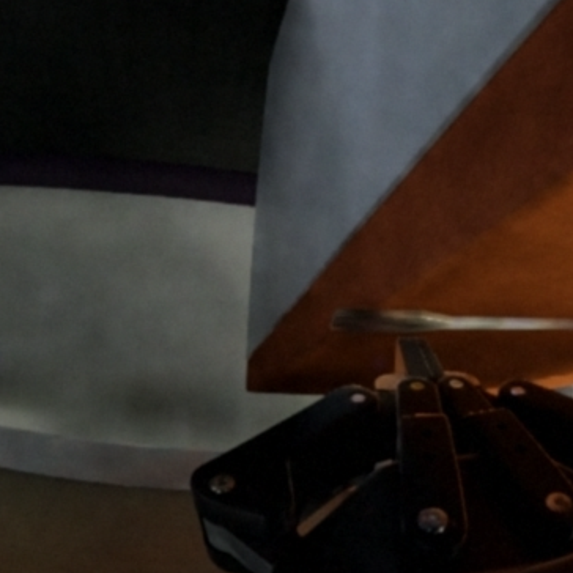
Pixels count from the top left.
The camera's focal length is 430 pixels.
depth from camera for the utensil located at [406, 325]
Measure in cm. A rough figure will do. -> 15 centimeters
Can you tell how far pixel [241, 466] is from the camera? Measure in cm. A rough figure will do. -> 9 centimeters
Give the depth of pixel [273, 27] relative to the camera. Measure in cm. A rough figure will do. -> 62 centimeters
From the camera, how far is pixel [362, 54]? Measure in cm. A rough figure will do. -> 18 centimeters
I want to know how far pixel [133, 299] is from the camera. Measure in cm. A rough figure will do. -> 88 centimeters
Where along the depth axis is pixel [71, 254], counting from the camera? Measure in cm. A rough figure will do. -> 88 centimeters
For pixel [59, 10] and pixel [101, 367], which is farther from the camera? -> Pixel [101, 367]
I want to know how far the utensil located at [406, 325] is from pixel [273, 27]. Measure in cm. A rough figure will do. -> 64 centimeters
